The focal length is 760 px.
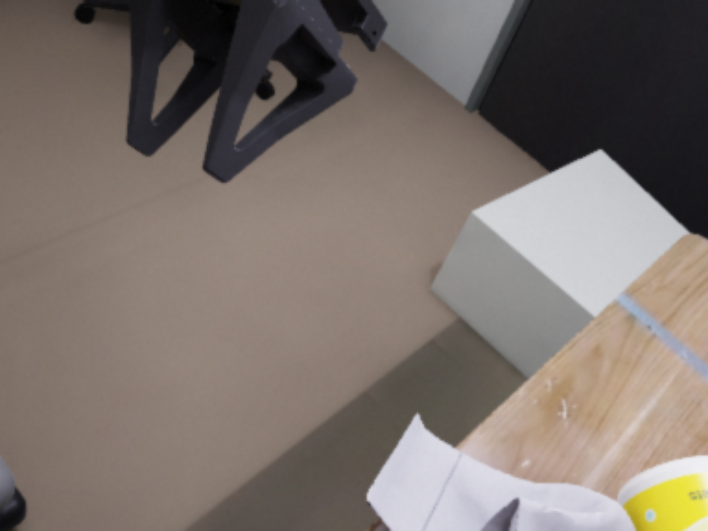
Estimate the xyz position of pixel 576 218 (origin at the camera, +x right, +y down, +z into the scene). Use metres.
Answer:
(0.561, -0.119, 1.901)

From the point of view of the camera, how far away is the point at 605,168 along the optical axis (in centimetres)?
208.9

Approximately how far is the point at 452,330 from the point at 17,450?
3.370ft

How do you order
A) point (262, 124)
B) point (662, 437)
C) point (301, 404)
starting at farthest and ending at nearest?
point (301, 404) > point (662, 437) > point (262, 124)

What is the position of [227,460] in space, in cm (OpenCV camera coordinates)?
(-25.5, 39.3, 154.8)

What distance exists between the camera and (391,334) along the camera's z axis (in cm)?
188.1

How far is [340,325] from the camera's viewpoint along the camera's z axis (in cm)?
185.6

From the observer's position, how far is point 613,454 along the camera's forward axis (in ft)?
2.346

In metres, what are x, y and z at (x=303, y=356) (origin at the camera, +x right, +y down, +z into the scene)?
(-0.117, 0.211, 1.765)

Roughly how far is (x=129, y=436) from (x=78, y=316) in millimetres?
312

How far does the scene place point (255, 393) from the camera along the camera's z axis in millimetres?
1667

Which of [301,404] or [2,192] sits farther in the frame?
[2,192]

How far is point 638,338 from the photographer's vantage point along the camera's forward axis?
32.71 inches

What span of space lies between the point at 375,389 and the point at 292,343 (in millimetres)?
221

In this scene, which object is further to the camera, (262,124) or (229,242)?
(229,242)

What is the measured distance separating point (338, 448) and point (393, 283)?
20.57 inches

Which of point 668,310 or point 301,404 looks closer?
point 668,310

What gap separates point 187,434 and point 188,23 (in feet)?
4.299

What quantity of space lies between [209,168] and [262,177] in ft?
5.977

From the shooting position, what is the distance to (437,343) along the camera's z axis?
6.241 ft

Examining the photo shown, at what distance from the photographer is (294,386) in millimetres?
1706

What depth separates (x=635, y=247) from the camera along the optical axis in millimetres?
1889

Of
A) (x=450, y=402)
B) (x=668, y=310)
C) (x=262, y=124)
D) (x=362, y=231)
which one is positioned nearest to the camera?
(x=262, y=124)
